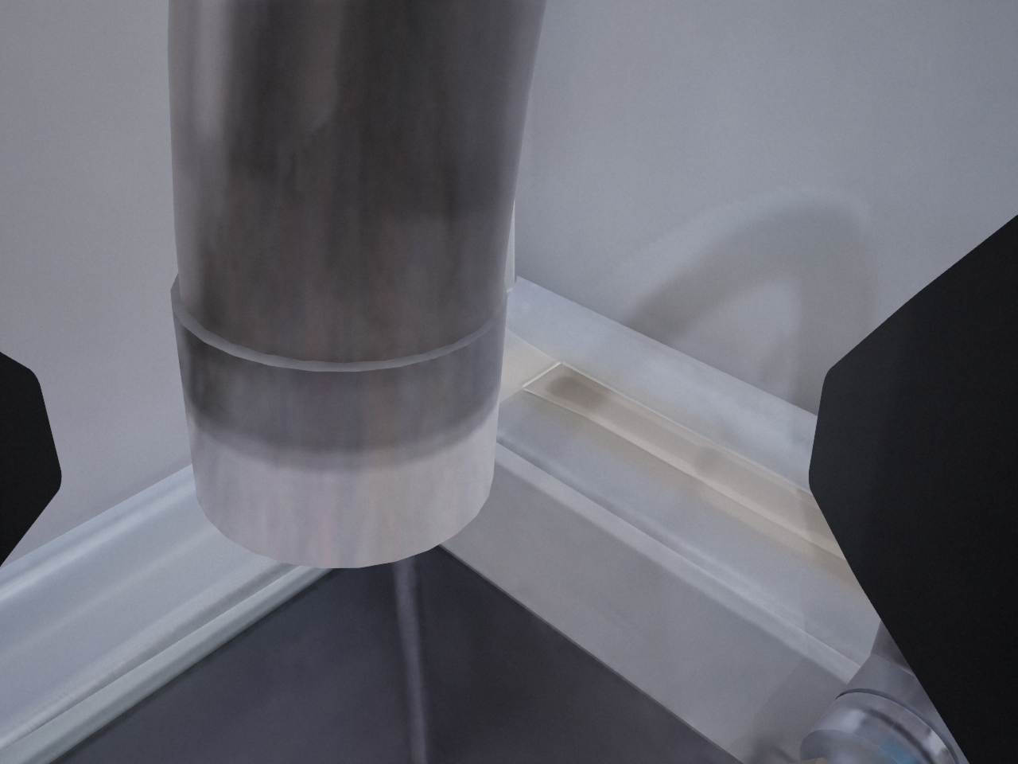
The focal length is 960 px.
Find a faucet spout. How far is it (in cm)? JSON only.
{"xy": [305, 337], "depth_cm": 5.8}
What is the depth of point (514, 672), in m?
0.437
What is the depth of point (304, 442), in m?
0.061
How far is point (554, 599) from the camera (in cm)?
40.9
